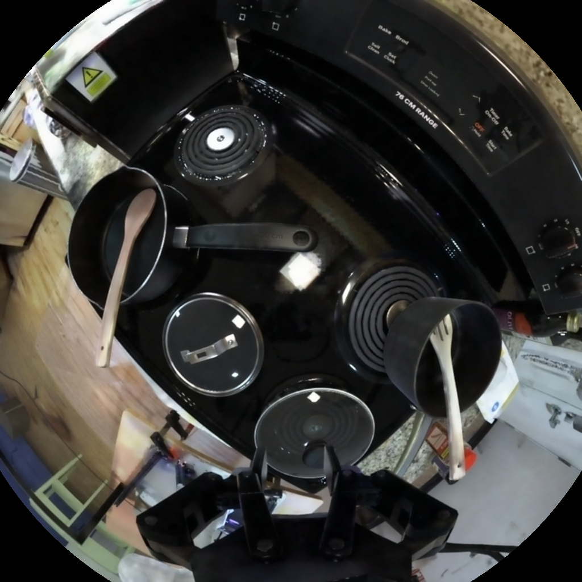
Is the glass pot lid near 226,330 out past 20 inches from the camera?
no
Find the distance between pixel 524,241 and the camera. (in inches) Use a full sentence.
The distance from the camera to pixel 524,241 is 7.8 inches.
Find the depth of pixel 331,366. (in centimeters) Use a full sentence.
Pixel 331,366 lies at roughly 37.2 centimeters from the camera.
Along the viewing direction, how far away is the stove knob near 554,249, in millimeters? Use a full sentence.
Along the camera's viewing axis, the stove knob near 554,249 is 147 millimeters out.
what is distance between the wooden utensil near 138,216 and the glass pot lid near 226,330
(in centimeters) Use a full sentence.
As the crow flies, the wooden utensil near 138,216 to the glass pot lid near 226,330 is 23.7 centimeters.
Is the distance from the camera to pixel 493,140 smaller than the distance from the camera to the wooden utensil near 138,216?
yes
